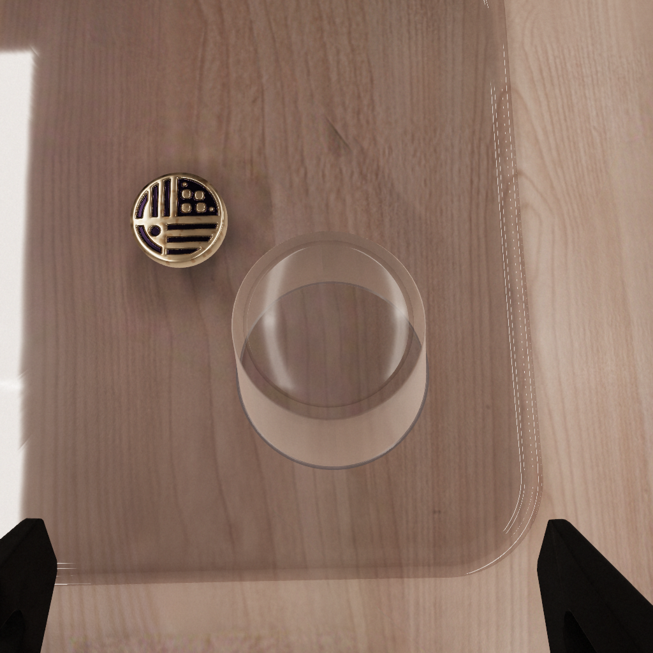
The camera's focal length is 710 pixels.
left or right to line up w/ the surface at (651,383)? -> right
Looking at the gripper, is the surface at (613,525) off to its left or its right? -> right
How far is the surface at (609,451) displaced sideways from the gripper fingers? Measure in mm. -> 109 millimetres right
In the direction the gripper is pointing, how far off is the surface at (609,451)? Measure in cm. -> about 10.3 centimetres
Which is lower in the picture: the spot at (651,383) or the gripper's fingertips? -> the gripper's fingertips
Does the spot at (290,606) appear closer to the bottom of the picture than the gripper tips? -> yes
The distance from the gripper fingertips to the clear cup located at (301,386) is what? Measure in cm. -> about 4.7 centimetres
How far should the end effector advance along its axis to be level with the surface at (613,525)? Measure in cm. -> about 8.4 centimetres
